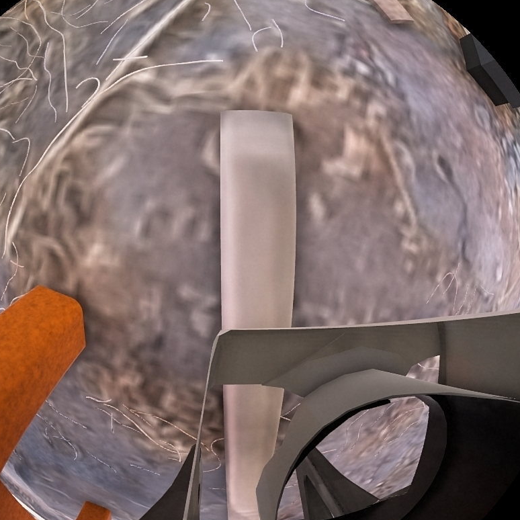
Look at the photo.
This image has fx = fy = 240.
Which way should you move, and how far in each direction, so you point directly at the spot at 344,94? Report lengths in inches.
=> To face the spot at 344,94 head-on, the hand should translate 1.7 in to the right and 6.6 in up.
Is the spot at 190,232 right of the gripper or left of it?
=> Compared with the jaws, the spot at 190,232 is off to the left.
How far does the hand need to go straight ahead to be even with the spot at 190,232? Report lengths in inches.
=> Measured along the approach axis, the fingertips are short of the spot at 190,232 by 1.0 in.
What's the horizontal offset of the spot at 169,46 from the tool tip in this view? Report lengths in inches.
=> Relative to the jaws, the side-to-side position of the spot at 169,46 is 1.5 in to the left.
The spot at 169,46 — depth? Report lengths in inches.
=> From the lens, the spot at 169,46 is about 2.8 in away.
Looking at this photo, what's the depth of the spot at 344,94? Report lengths in inches.
=> The distance from the camera to the spot at 344,94 is 3.0 in.
